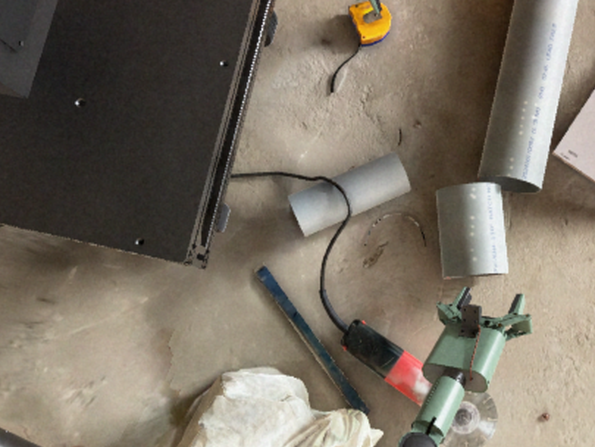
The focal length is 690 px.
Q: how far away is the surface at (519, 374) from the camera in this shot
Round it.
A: Approximately 118cm
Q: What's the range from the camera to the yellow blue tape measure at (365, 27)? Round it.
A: Approximately 126cm
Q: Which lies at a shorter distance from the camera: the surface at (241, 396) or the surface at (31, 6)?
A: The surface at (31, 6)
